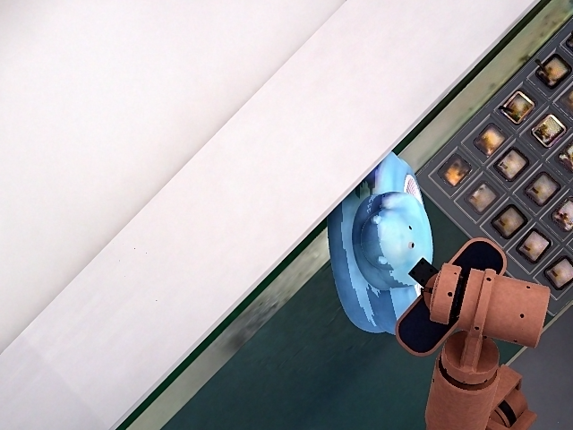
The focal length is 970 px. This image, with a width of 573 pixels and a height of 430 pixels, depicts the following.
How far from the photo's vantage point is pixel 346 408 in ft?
4.95

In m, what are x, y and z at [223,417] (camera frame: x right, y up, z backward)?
(-0.099, -0.318, -1.534)

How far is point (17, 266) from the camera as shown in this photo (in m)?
1.12

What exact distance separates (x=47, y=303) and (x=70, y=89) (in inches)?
9.74

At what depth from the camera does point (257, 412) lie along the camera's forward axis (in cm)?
152.8

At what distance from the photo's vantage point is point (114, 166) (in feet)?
3.65

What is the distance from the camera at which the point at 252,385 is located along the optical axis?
1.53 metres

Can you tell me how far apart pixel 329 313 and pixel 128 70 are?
0.57m

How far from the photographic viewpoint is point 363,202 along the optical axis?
127.4 centimetres

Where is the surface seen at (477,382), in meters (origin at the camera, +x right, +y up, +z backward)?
(0.190, -0.166, -0.968)

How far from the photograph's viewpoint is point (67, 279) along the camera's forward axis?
43.76 inches

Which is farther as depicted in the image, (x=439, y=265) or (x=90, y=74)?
(x=439, y=265)

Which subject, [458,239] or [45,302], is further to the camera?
[458,239]

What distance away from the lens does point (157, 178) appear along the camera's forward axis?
1105 mm

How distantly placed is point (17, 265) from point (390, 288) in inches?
18.49

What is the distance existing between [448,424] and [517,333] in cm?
16.5

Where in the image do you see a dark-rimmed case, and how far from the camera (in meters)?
(547, 128), 1.480 meters

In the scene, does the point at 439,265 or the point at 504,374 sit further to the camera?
the point at 439,265
